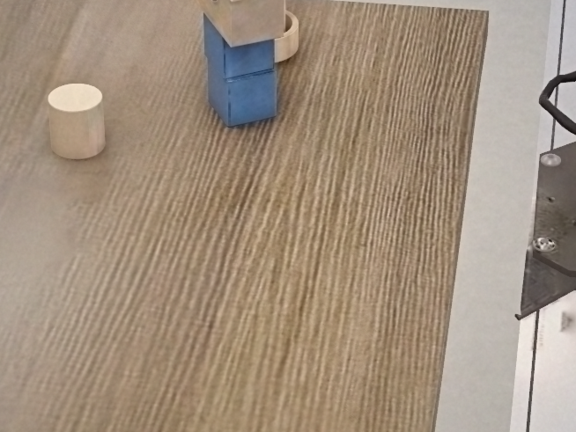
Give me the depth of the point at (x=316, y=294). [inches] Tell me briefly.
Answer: 41.2 in or so.
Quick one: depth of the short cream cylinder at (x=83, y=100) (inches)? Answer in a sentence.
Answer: It's about 44.8 in away.
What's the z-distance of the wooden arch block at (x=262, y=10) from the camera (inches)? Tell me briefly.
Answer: Approximately 44.1 in.
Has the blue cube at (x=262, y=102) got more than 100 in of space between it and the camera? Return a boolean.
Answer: False
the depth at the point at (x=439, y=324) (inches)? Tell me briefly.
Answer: Around 40.4 in.
